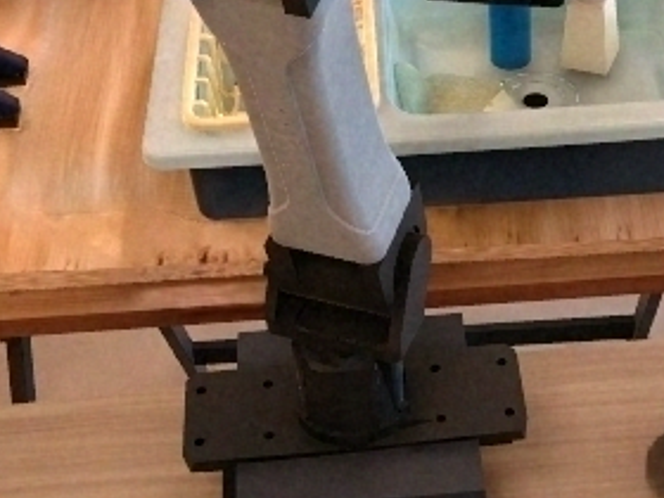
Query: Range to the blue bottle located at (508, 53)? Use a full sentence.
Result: Seen from the camera, the blue bottle located at (508, 53) lies at a depth of 1.187 meters.
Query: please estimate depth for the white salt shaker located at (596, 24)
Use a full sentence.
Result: The white salt shaker located at (596, 24) appears at a camera distance of 1.160 meters.
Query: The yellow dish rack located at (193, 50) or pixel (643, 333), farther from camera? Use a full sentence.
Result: Looking at the yellow dish rack located at (193, 50) and pixel (643, 333), the one further back is pixel (643, 333).
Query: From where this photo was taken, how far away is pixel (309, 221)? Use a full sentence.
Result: Relative to the camera, pixel (309, 221) sits at a depth of 0.845 meters.
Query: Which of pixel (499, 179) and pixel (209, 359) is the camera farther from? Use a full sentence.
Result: Seen from the camera, of pixel (499, 179) and pixel (209, 359) the further one is pixel (209, 359).
